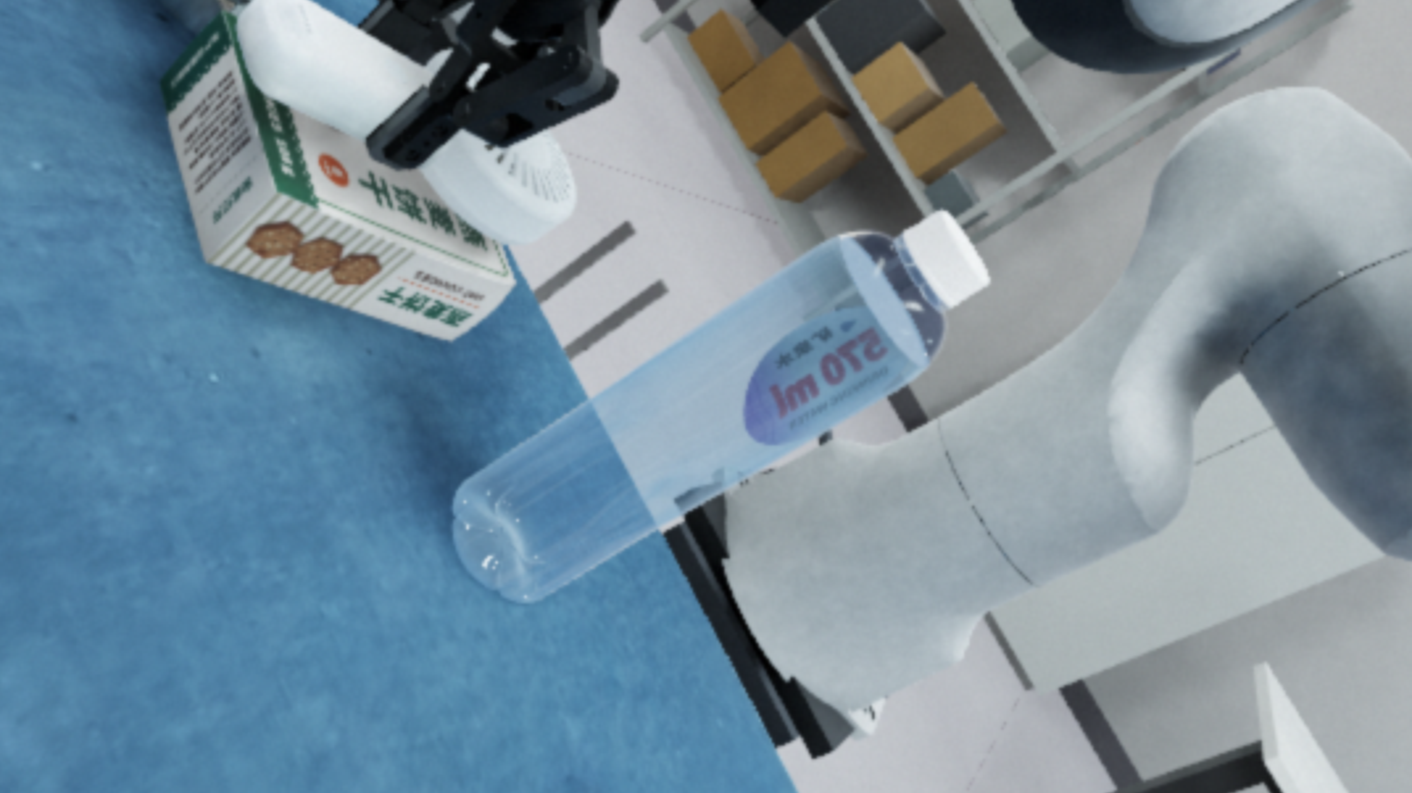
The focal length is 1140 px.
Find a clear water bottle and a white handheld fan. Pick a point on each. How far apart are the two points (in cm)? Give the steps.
Clear water bottle: at (839, 306), depth ≈ 39.6 cm
White handheld fan: at (312, 61), depth ≈ 42.1 cm
Gap in the image plane ≈ 21.0 cm
Depth gap = 42.1 - 39.6 = 2.5 cm
Distance = √(gap in the image plane² + depth gap²) = √(21.0² + 2.5²) = 21.1 cm
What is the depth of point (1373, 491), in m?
0.511
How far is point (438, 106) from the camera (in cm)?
44.5
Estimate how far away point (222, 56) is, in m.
0.468
